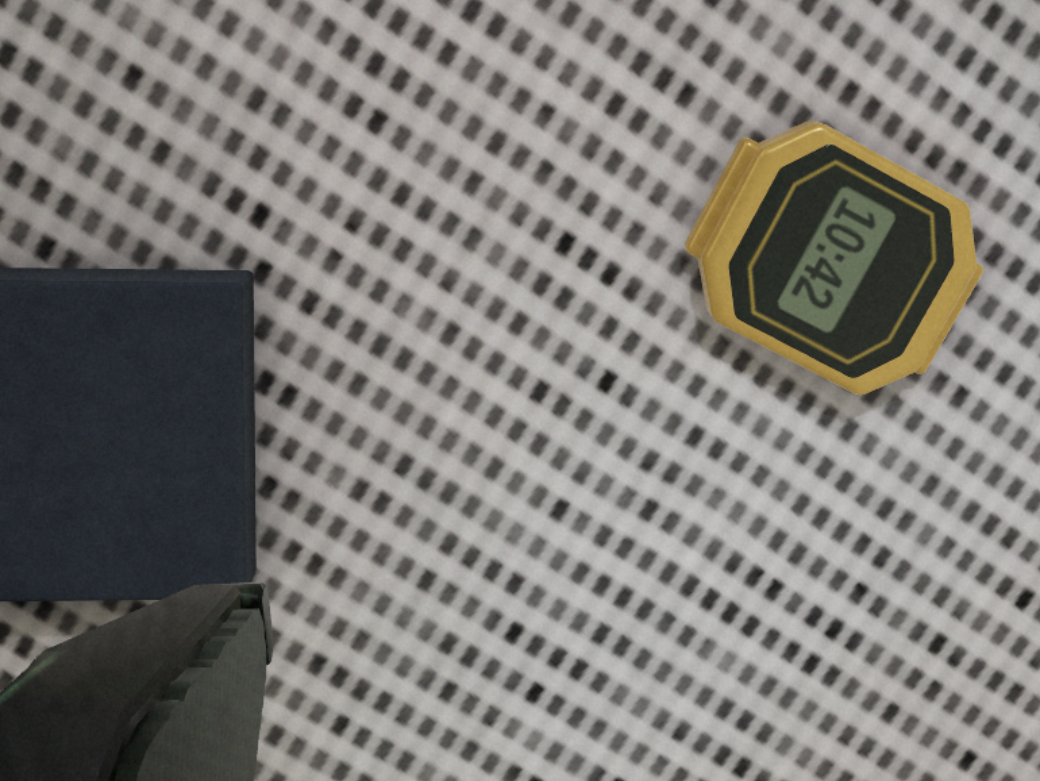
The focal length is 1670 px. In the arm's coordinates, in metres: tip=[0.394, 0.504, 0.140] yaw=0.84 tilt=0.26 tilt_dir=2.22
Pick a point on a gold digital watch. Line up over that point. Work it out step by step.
Gold digital watch: at (878, 253)
Going straight down, the gripper lands at: (575, 293)
Offset right in the picture: about 0.043 m
Offset up in the picture: about 0.008 m
Picture right, in the arm's axes = (cos(yaw), sin(yaw)) = (cos(0.84), sin(0.84)) = (0.667, 0.745)
Picture up, in the arm's axes = (-sin(yaw), cos(yaw)) = (-0.745, 0.667)
Move = offset right * picture right + offset up * picture up = 0.043 * (0.667, 0.745) + 0.008 * (-0.745, 0.667) = (0.023, 0.037) m
Target = tip + move = (0.394, 0.504) + (0.023, 0.037) = (0.417, 0.541) m
Distance to move = sqrt(0.023^2 + 0.037^2) = 0.044 m
Lined up before moving (within 0.02 m)? 0.044 >= 0.02, so no
